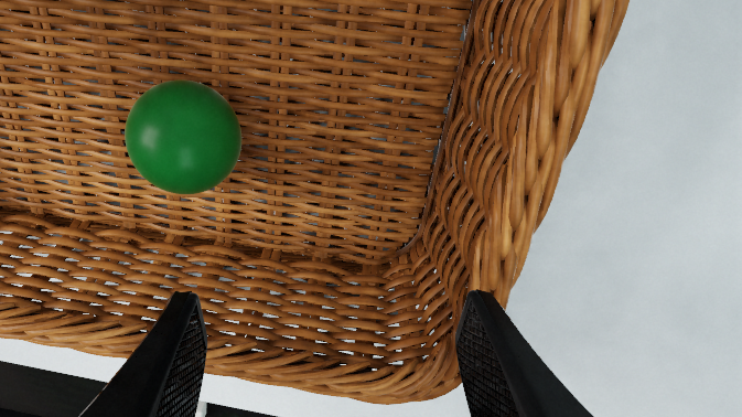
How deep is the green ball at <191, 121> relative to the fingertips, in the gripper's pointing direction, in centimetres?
7.4 cm.

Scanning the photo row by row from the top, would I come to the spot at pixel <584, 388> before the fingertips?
No.

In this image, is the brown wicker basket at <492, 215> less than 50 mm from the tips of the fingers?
No.

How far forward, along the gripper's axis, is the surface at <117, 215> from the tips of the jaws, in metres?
0.110 m.

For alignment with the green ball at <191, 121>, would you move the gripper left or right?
Left.

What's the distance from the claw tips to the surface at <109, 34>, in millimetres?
150 mm.

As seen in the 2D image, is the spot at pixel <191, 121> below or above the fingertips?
Above.

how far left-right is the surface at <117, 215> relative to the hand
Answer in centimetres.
10.3 cm left.

